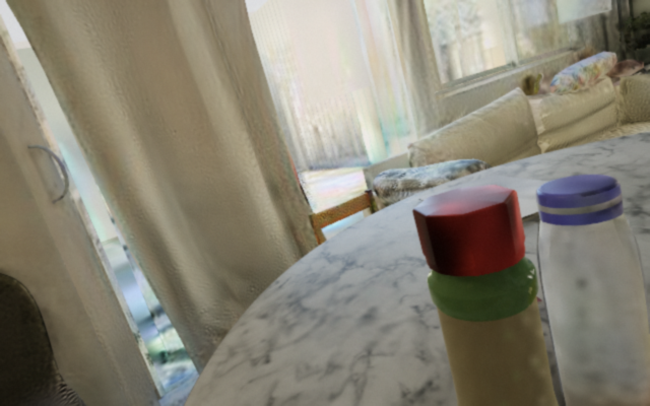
The spot at [508, 360] — depth?
(a) 19.0 cm
(b) 39.3 cm
(c) 9.2 cm
(c)
Give me the range from the camera to the green bottle at pixel [498, 351].
(a) 0.9 cm
(b) 4.3 cm
(c) 9.2 cm
(d) 2.0 cm
(c)
distance camera the spot at [591, 212]
(a) 4.7 cm
(b) 9.5 cm
(c) 19.4 cm
(c)
I'm wondering how far the green bottle at pixel [498, 351] is from the spot at [587, 249].
(a) 26.0 cm
(b) 13.2 cm
(b)
What's the range from the camera to the spot at [329, 280]?
(a) 108.8 cm
(b) 10.9 cm
(c) 23.5 cm
(d) 50.6 cm
(d)
Report the point-to-point distance between the spot at [316, 302] and the spot at [591, 212].
(a) 7.0 cm
(b) 31.7 cm
(c) 3.3 cm
(d) 14.9 cm
(b)
